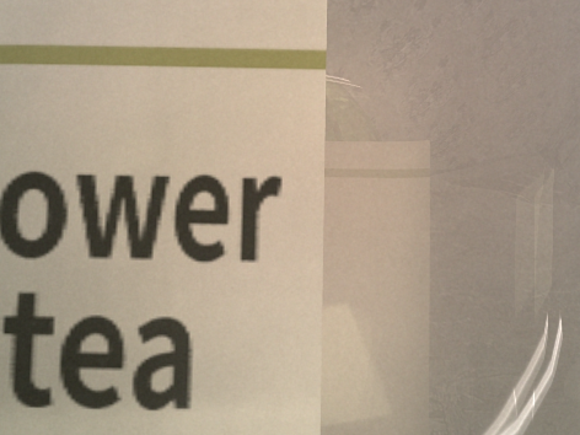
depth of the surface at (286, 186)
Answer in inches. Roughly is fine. Seen from the camera, the surface at (286, 186) lies at a depth of 2 in.
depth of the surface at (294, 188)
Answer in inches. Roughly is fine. Seen from the camera, the surface at (294, 188) lies at a depth of 2 in.
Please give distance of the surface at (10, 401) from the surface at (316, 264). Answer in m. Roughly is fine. The segment joining the surface at (10, 401) and the surface at (316, 264) has a length of 0.02 m.
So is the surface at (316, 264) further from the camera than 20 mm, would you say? yes
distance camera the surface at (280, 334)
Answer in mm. The camera sees the surface at (280, 334) at a depth of 44 mm.
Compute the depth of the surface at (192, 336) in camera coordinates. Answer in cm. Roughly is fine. From where the picture was taken, the surface at (192, 336) is about 4 cm away.
